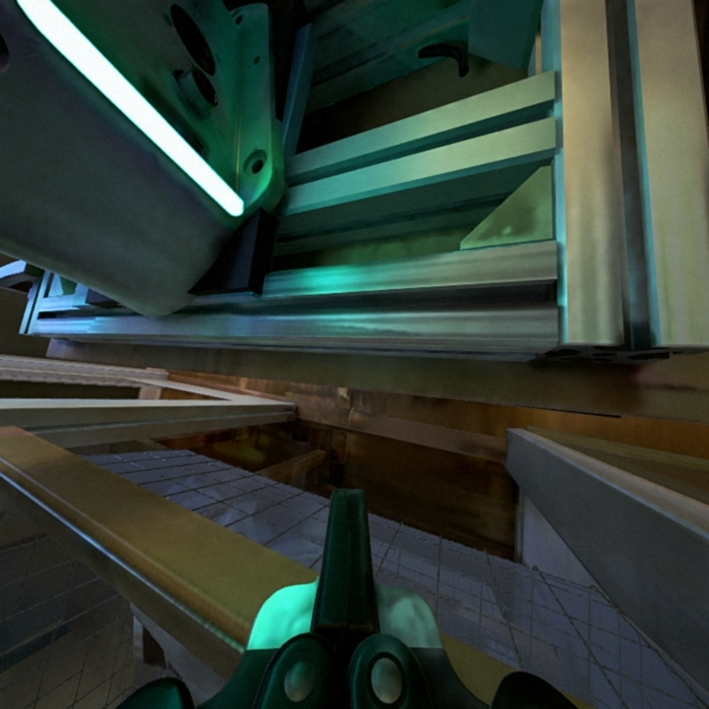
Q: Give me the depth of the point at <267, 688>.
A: About 3.4 centimeters from the camera.
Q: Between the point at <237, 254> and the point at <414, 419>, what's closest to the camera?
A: The point at <237, 254>, by the look of it.
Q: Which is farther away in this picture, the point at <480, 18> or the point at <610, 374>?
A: It would be the point at <480, 18>.
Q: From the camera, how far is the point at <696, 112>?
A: I'd say 7.8 centimeters.
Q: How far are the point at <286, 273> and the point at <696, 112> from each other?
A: roughly 16.0 centimeters
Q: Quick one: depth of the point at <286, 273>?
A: Somewhere near 13.0 centimeters.
